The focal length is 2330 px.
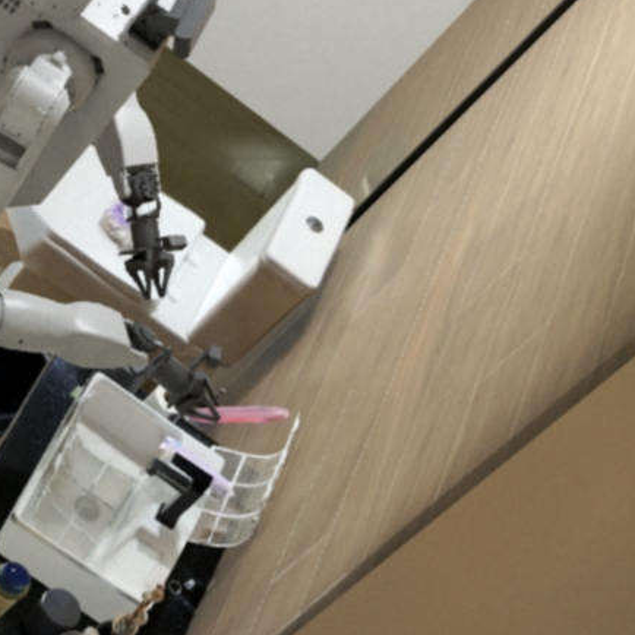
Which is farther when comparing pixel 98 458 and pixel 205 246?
pixel 205 246

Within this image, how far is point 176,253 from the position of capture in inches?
219.51

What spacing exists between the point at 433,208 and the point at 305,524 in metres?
1.033

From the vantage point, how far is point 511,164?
4690 millimetres

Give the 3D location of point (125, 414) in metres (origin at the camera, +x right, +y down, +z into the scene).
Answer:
(-0.381, 0.193, 4.619)

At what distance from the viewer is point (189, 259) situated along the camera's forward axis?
5.634m

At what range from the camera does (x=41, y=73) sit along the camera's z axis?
3.970m

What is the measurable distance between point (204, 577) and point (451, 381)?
0.849m

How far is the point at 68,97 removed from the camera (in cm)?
398.8

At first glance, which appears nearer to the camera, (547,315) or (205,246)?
(547,315)

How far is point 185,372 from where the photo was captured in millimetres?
4438

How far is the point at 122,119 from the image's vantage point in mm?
4630

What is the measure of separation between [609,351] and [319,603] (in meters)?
0.755

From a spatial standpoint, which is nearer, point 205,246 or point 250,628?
point 250,628

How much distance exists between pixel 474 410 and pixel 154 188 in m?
1.104

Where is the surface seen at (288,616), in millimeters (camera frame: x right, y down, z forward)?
(-49, 509, 3969)

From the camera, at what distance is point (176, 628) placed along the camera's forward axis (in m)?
4.517
